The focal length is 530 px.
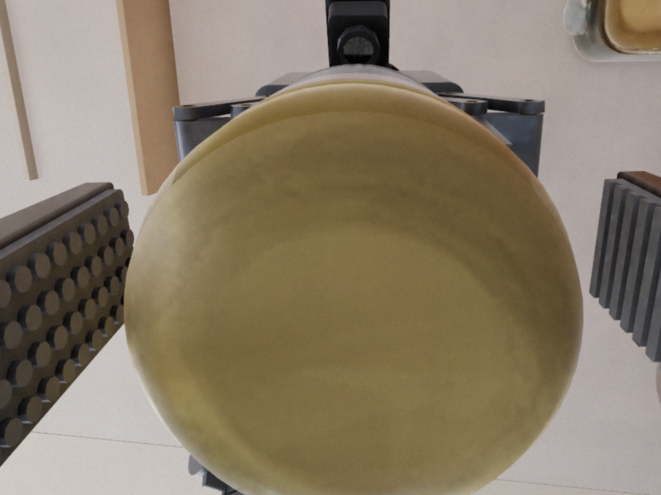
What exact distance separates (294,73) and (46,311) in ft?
0.856

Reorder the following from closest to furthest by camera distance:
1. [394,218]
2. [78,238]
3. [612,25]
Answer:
[394,218]
[78,238]
[612,25]

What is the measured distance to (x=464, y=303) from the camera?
0.057m

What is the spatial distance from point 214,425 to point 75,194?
4.5 centimetres

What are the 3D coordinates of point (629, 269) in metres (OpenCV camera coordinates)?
(0.047, 0.003, 0.079)

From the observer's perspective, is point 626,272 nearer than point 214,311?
No

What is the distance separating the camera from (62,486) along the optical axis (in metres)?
0.999

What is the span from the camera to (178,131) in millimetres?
186

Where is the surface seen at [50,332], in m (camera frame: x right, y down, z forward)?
(-0.036, 0.011, 0.072)

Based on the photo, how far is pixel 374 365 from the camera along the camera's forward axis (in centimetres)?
6.1

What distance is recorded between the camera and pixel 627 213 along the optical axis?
79 millimetres

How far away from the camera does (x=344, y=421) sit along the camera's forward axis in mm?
64

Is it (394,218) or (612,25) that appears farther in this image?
(612,25)

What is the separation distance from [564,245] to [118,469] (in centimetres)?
105.3

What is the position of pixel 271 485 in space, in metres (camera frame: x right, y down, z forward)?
(-0.007, 0.030, 0.068)

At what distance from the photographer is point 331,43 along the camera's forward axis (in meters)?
0.214

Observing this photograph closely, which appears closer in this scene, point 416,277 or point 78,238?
point 416,277

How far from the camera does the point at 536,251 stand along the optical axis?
0.056m

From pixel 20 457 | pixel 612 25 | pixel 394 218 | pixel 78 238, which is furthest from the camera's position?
pixel 20 457

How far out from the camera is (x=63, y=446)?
3.180ft

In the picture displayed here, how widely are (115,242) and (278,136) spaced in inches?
1.78

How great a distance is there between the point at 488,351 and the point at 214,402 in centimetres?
3.3

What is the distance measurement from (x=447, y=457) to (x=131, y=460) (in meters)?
1.007
